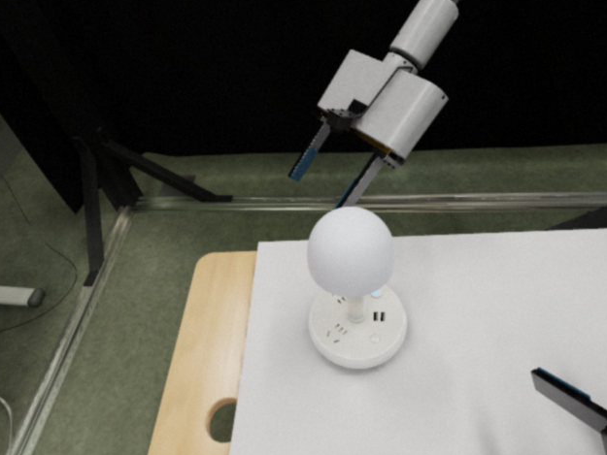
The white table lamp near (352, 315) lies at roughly 506mm from the camera.
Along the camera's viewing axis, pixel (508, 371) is 488mm out.
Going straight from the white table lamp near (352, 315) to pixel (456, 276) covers 168mm.
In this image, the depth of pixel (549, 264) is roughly 572mm.
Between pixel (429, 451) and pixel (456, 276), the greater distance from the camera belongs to pixel (456, 276).
